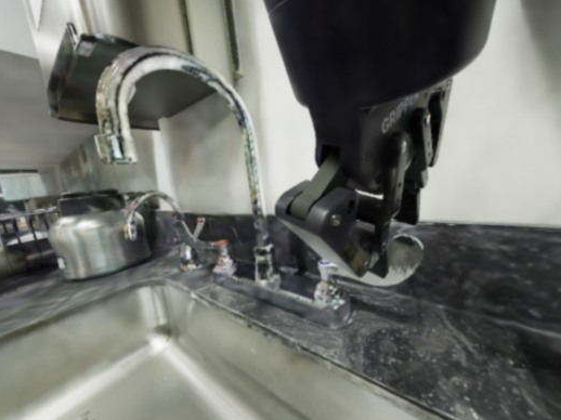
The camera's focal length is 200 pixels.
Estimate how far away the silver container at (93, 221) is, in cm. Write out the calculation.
Actual span ≈ 18.0 cm
Opposite edges: (86, 190), (106, 275)
Span in pixels = √((106 − 86)² + (275 − 190)²) = 87 px
Distance from the camera = focal length × actual span ÷ span in pixels = 200 × 18.0 ÷ 87 = 41.4 cm
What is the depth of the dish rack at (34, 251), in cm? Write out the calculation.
Actual span ≈ 14.3 cm
Opposite edges: (9, 213), (17, 274)
Span in pixels = √((17 − 9)² + (274 − 213)²) = 62 px
Distance from the camera = focal length × actual span ÷ span in pixels = 200 × 14.3 ÷ 62 = 46.1 cm
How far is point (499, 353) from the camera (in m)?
0.174
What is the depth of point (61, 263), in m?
0.402
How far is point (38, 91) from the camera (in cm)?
53.5
